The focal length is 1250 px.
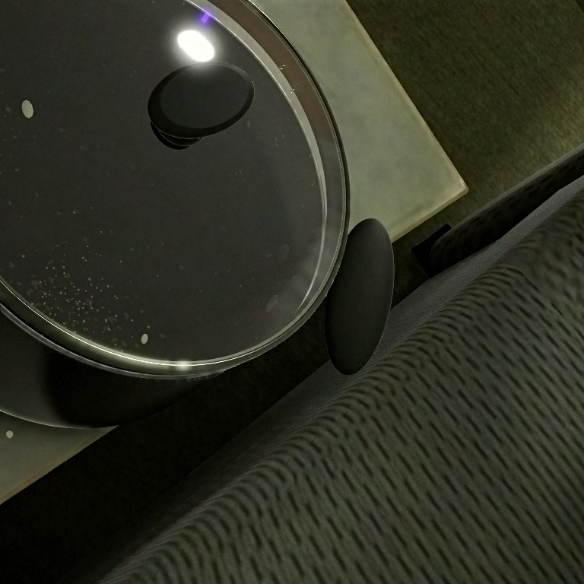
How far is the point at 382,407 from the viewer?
2.814 ft

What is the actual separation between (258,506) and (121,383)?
0.215 meters

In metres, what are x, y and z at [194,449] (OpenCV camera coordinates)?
(-0.097, 0.156, 1.236)

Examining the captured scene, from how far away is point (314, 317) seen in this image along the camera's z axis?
137.8cm

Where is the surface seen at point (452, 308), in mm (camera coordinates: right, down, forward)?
(121, 12, 945)

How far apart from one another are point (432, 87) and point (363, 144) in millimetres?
779

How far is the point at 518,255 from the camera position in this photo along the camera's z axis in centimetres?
100.0

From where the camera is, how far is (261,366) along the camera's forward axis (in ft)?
4.317

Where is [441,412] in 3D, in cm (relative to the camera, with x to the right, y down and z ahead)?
(10.6, 8.5, 88.2)

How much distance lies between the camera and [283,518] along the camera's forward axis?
0.782 metres

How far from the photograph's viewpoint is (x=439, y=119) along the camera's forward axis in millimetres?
1606

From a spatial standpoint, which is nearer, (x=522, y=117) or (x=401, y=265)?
(x=401, y=265)

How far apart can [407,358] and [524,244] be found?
0.182m

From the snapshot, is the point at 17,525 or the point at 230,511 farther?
the point at 17,525

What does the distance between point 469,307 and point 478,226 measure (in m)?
0.443

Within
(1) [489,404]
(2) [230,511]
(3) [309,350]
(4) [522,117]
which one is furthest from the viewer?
(4) [522,117]

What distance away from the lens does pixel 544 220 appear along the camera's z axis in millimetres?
1059

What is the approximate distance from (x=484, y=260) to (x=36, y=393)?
542 millimetres

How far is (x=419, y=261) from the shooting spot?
149.2cm

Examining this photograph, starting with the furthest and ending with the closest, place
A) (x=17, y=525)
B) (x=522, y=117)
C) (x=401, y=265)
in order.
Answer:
(x=522, y=117)
(x=401, y=265)
(x=17, y=525)

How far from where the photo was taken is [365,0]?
160.9cm

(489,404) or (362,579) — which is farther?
(489,404)

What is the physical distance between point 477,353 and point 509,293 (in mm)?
68
